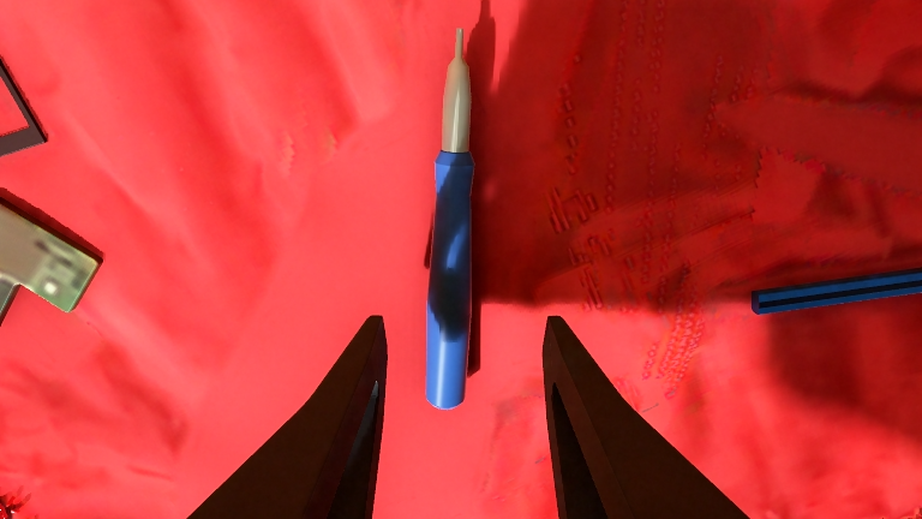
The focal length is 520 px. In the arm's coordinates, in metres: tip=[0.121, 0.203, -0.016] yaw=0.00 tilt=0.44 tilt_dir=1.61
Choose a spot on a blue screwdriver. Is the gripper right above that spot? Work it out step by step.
Blue screwdriver: at (455, 345)
Where the gripper would land: (465, 310)
Gap right in the image ≈ -0.003 m
Gap up in the image ≈ -0.010 m
Image right, in the arm's axes = (cos(yaw), sin(yaw)) = (cos(0.00), sin(0.00)) = (1.000, 0.000)
Image up, in the arm's axes = (-sin(yaw), cos(yaw)) = (0.000, 1.000)
Move = gap right * image right + gap up * image up = -0.003 * (1.000, 0.000) + (-0.010) * (0.000, 1.000) = (-0.003, -0.010) m
Target = tip + move = (0.121, 0.203) + (-0.003, -0.010) = (0.118, 0.193) m
Length of the move = sqrt((-0.003)^2 + (-0.010)^2) = 0.010 m
Lined up (within 0.02 m)? 0.010 < 0.02, so yes
